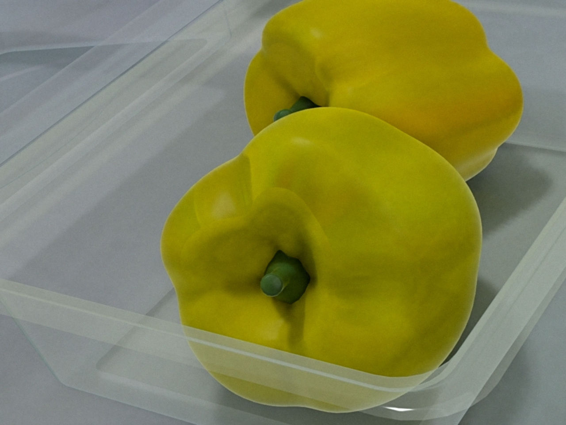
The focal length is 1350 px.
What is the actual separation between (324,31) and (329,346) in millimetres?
114

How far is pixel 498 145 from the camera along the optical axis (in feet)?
1.407

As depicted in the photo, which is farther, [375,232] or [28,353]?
[28,353]

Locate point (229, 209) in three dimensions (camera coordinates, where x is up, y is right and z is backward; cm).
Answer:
(0.1, -1.3, -33.3)

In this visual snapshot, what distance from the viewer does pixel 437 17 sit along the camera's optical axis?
41.8 cm

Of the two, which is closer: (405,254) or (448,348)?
(405,254)

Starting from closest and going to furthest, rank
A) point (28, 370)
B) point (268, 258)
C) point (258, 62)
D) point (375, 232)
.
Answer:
point (375, 232), point (268, 258), point (28, 370), point (258, 62)

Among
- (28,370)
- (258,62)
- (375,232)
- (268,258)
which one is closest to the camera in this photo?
(375,232)

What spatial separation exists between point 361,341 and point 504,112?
126mm

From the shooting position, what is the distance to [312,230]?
32.1 centimetres

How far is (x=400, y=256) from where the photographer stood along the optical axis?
318 mm

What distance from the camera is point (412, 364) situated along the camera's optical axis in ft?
1.077

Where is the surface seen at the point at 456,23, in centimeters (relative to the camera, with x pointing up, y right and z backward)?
(5.9, 5.4, -42.2)

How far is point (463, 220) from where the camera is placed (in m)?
0.333

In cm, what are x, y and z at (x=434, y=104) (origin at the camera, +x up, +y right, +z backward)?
(3.2, 4.5, -40.1)

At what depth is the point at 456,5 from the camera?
0.430m

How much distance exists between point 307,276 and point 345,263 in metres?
0.018

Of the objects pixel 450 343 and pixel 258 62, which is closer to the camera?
pixel 450 343

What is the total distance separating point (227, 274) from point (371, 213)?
0.043 metres

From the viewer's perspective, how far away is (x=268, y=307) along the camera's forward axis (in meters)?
0.338

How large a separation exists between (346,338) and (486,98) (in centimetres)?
12.2

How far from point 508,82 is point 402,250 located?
0.122 meters

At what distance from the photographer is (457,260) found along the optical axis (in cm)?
33.0
